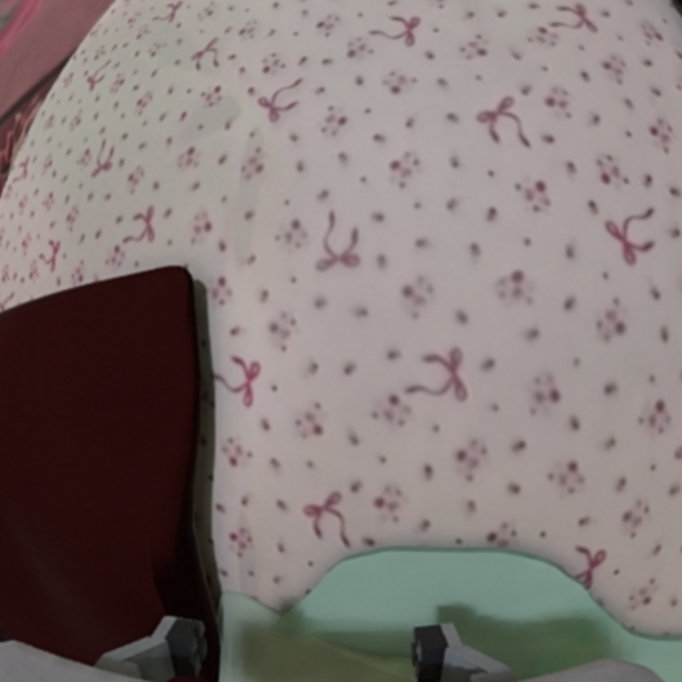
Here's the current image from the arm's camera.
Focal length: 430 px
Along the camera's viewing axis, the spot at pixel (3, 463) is 0.194 m out.
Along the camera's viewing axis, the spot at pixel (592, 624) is 0.152 m out.
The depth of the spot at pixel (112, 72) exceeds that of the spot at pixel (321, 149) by 0.057 m.
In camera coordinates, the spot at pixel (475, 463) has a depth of 0.181 m.
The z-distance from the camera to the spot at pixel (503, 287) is 0.179 m.
